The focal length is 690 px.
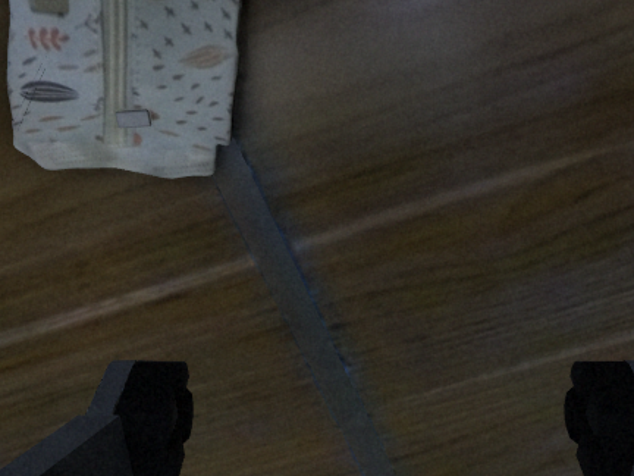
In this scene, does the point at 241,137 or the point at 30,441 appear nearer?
the point at 241,137

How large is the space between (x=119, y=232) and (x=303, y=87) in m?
0.112

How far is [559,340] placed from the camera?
34.4cm

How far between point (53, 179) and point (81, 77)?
2.36 inches

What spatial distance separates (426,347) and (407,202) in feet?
0.276

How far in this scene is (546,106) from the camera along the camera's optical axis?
11.18 inches

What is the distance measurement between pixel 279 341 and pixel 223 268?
5.1 centimetres

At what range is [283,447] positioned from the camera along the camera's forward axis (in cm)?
39.1

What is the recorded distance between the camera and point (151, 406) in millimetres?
127

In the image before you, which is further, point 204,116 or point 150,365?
point 204,116

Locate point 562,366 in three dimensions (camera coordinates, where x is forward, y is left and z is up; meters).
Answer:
(0.352, -0.128, -0.067)

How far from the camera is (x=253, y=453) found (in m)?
0.395

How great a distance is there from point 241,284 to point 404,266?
7.9cm

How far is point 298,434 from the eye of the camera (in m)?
0.386

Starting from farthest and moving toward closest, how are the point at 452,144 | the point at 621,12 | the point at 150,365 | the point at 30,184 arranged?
the point at 30,184
the point at 452,144
the point at 621,12
the point at 150,365

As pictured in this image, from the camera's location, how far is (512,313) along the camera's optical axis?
33.7 centimetres

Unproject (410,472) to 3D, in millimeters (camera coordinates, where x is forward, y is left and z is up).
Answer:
(397, -54, -136)

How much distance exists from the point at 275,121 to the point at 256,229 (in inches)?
2.12

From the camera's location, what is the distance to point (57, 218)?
1.061 feet

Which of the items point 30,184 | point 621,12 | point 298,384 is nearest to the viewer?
point 621,12

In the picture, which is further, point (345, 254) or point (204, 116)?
point (345, 254)

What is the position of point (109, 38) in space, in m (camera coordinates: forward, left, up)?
(0.266, 0.078, 0.075)

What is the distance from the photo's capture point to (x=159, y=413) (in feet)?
0.412
